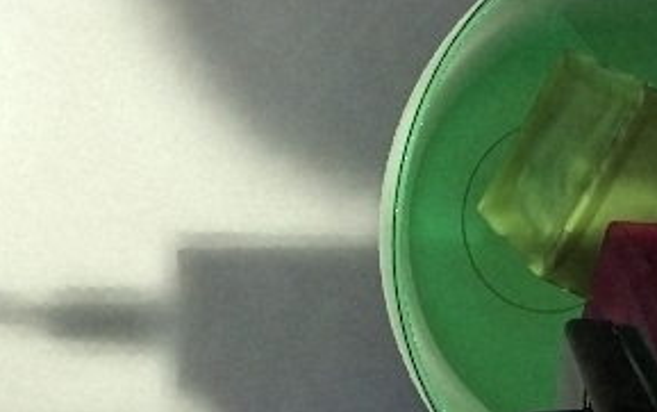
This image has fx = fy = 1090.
- Between the surface at (273, 317) and the green block at (617, 162), how far is it (cm)? Number only.
= 10.7
- Say whether the green block at (617, 162) sits closer to the lens than the surface at (589, 344) does.
= No.
- how far away is the surface at (230, 158) from the surface at (533, 137)
Use cm. Number only.
= 8.5
- distance camera the surface at (273, 317)
Use cm. Number only.
= 30.9
- Between the surface at (323, 381) and the surface at (589, 344), what's the distance (cm)? Number only.
= 16.9
- The surface at (80, 96) closer than 10 cm to the lens?
= No.
